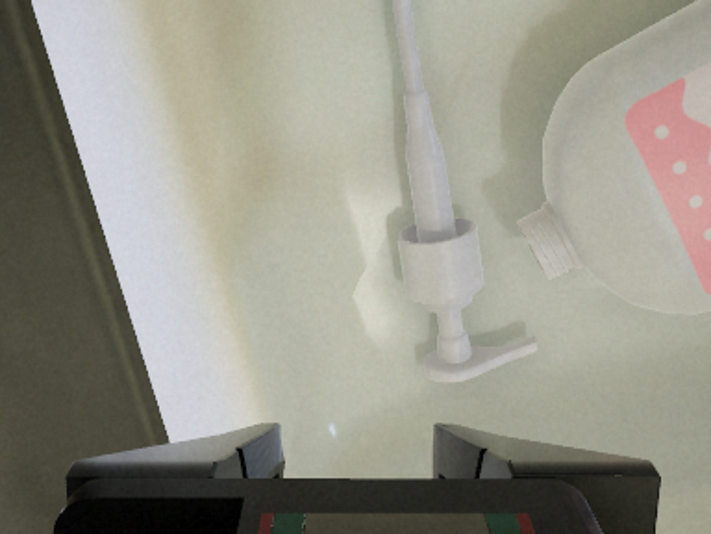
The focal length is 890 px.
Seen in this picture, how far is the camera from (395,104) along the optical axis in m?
0.311

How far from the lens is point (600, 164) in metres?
0.270

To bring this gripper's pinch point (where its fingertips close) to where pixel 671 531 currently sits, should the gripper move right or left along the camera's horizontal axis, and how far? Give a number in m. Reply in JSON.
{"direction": "right", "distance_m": 0.100}

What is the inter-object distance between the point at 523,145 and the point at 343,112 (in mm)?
66

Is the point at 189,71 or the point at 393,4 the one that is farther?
the point at 393,4

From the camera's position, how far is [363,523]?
0.352 feet

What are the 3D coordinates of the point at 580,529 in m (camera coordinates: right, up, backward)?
(0.027, -0.032, -0.108)

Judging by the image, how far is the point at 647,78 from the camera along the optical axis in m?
0.265

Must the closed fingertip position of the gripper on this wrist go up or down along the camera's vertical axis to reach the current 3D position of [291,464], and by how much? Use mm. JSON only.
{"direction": "down", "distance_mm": 26}

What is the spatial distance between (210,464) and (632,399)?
24.3 cm

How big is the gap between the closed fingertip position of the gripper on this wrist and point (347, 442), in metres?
0.134

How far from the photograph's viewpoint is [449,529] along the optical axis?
0.349 ft

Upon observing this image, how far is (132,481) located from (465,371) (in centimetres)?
21.4

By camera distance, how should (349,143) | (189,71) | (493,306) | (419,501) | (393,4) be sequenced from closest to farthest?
1. (419,501)
2. (189,71)
3. (393,4)
4. (349,143)
5. (493,306)

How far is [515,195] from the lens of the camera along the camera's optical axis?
1.061ft

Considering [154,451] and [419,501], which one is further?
[154,451]

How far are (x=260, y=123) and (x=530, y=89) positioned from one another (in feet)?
0.315

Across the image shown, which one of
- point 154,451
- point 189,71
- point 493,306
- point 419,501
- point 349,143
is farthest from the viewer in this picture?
point 493,306

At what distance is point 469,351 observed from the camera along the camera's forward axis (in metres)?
0.327

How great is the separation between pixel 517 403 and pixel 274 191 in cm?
12.2

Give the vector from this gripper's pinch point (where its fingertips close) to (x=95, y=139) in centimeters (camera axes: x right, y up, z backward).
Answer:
(-6.0, 7.1, -0.3)

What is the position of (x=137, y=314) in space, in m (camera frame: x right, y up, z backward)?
(-0.052, -0.011, -0.211)

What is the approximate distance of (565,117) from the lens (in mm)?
279

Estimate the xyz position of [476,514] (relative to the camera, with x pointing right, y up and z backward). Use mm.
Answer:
(15, -31, -110)

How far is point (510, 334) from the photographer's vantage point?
33.7 centimetres

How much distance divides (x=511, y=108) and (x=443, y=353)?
91 millimetres

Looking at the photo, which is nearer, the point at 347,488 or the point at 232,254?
the point at 347,488
